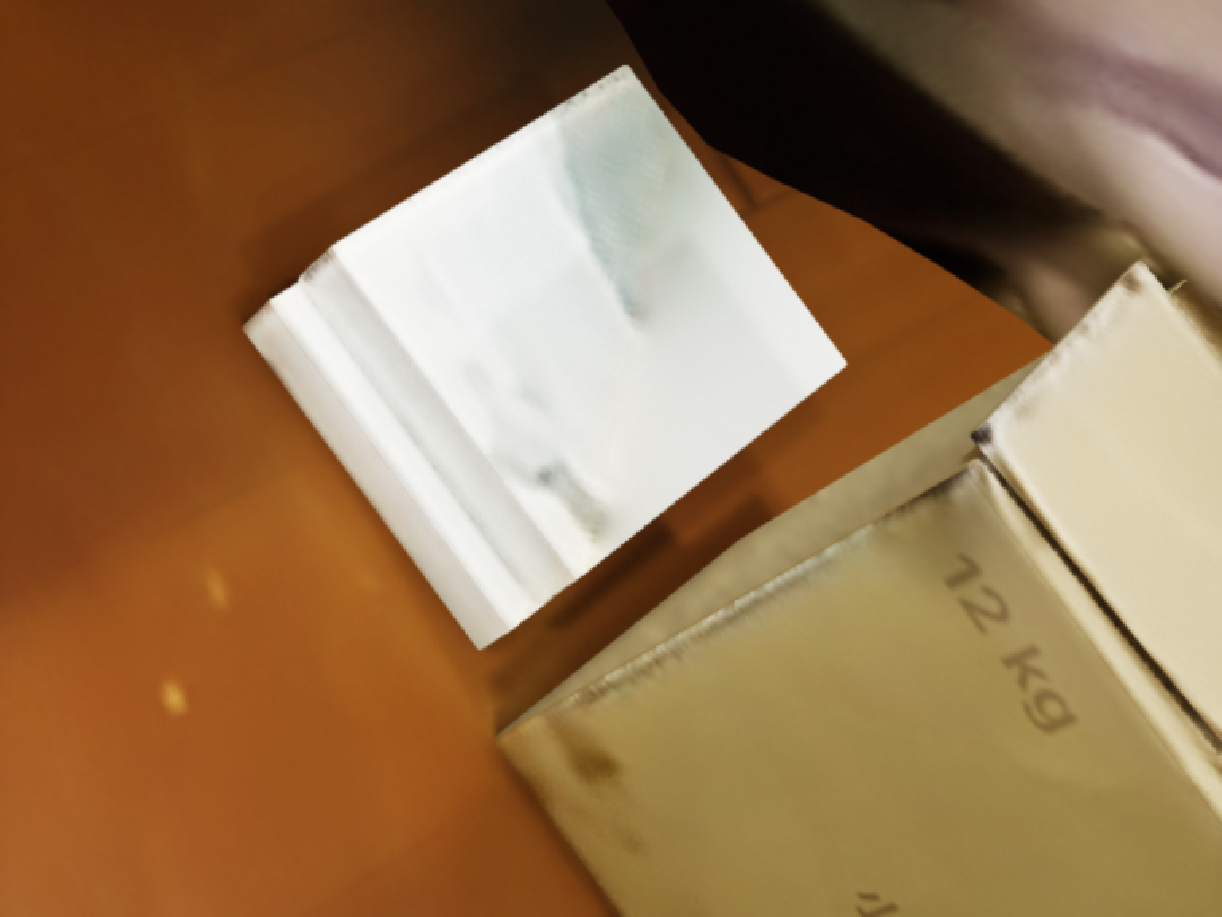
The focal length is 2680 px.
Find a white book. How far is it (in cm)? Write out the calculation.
Position in the image: (470, 581)
Edge pixels: (258, 310), (520, 623)
Span in the image = √((520 − 258)² + (623 − 310)²) = 408 px
Real span ≈ 12.3 cm
Distance from the camera = focal length × real span ÷ span in the image = 2680 × 12.3 ÷ 408 = 80.8 cm
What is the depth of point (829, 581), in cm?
67.4
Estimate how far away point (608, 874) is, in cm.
80.3
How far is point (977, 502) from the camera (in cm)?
62.7
